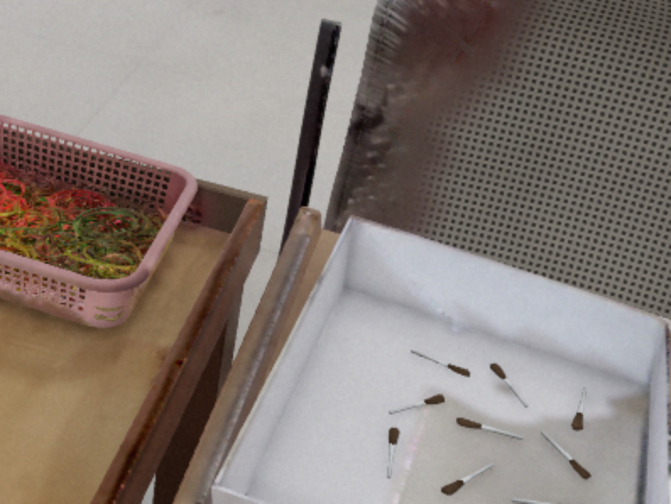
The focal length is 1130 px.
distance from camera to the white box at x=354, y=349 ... 0.798m
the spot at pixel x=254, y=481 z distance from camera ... 0.684m
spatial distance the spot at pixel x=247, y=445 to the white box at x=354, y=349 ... 0.165m
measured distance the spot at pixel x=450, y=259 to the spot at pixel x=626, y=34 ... 0.366m
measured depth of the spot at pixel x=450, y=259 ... 0.820m
